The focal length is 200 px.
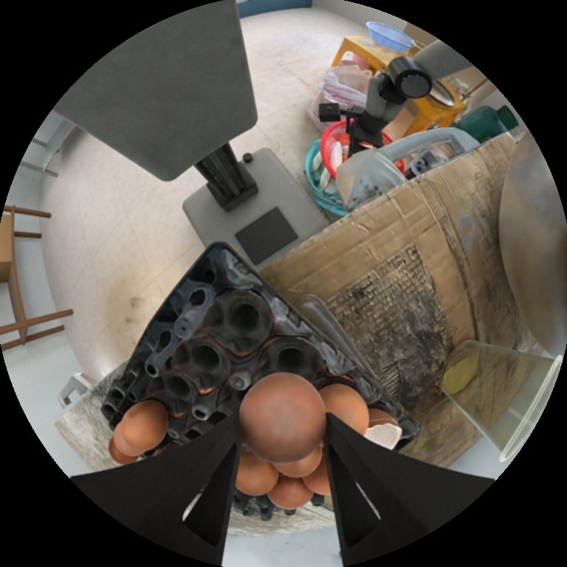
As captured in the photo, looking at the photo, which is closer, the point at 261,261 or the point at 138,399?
the point at 138,399

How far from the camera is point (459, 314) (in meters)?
0.167

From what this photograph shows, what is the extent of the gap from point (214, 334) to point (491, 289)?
32.9 cm

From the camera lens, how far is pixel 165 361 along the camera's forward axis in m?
0.114

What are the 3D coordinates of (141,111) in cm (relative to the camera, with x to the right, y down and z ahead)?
(-12.7, -15.3, 9.7)

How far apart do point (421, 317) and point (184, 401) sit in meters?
0.236

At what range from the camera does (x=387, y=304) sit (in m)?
0.166

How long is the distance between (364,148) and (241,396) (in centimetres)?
45.8

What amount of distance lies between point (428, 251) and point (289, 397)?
18.7 centimetres

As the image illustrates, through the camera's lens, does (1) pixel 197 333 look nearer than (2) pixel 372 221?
Yes

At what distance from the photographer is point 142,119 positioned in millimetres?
106

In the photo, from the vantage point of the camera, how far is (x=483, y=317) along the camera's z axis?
167mm

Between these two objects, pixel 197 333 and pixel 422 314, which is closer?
pixel 197 333

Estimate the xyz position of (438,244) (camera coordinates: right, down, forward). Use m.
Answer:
(0.160, -0.041, 0.161)

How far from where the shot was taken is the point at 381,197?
0.519 ft

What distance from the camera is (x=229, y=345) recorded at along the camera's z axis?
0.129m

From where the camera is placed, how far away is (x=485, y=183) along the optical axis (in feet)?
0.496
